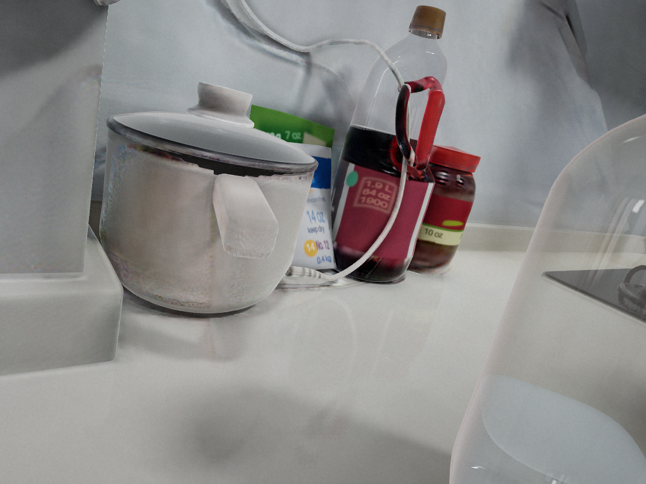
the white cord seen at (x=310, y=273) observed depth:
44 cm.
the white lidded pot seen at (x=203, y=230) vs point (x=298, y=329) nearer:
The white lidded pot seen at (x=203, y=230).
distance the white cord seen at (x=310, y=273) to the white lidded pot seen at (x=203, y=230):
15 cm.
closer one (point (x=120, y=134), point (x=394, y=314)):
Point (x=120, y=134).
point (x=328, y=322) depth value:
40 cm.
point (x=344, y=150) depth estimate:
51 cm.
